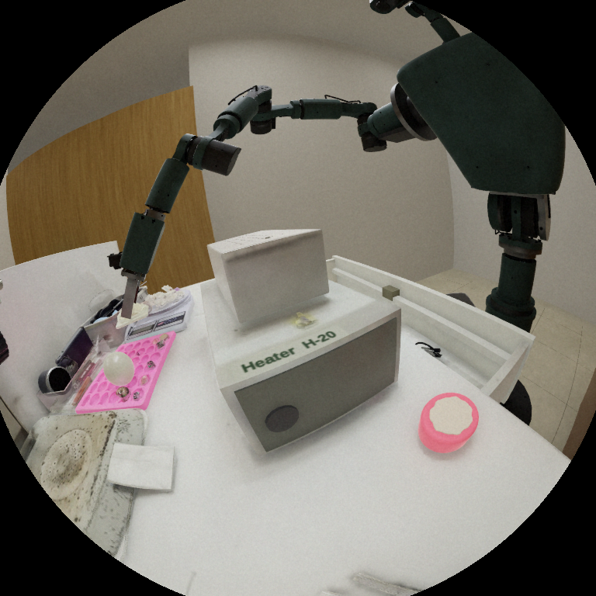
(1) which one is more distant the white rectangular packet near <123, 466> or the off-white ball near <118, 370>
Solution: The off-white ball
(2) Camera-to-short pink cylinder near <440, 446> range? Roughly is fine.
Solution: About 4 inches
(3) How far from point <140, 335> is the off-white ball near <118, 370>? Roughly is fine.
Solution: About 7 inches
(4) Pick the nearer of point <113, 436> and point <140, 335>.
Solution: Point <113, 436>
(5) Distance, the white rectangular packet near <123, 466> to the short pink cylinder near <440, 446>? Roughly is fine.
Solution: About 9 inches
